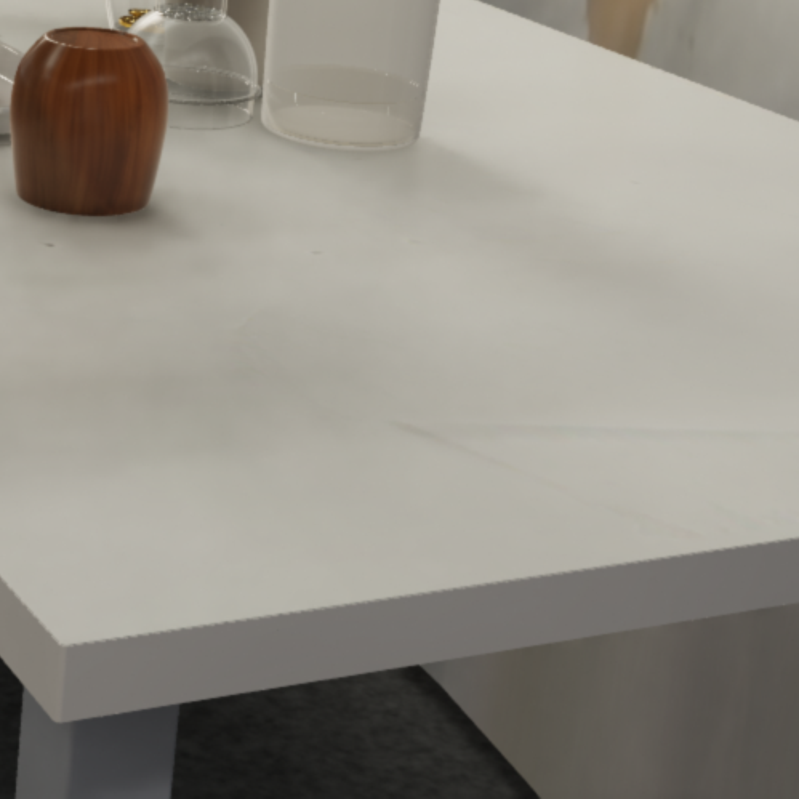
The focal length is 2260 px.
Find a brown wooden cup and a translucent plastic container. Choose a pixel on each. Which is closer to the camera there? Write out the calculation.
Brown wooden cup: pixel (72, 133), depth ≈ 105.4 cm
Translucent plastic container: pixel (357, 96), depth ≈ 121.2 cm
Comparison: 105.4 < 121.2
Closer to the camera: brown wooden cup
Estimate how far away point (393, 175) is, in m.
1.19
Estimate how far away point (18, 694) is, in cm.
209.9
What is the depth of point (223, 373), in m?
0.89
